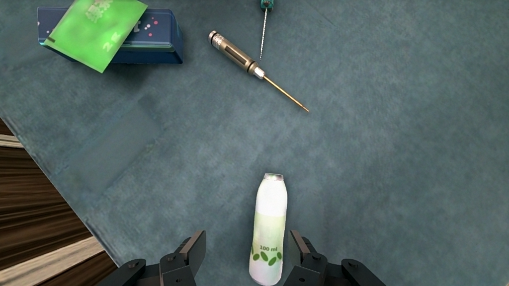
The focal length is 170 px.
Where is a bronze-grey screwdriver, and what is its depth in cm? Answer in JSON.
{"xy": [214, 36], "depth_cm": 23.1}
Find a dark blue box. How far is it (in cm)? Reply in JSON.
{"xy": [157, 58], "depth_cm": 23.0}
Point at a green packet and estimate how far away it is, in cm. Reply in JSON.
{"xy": [102, 19], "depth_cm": 19.9}
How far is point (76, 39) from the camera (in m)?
0.198
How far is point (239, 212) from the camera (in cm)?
22.0
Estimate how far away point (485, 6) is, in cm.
26.5
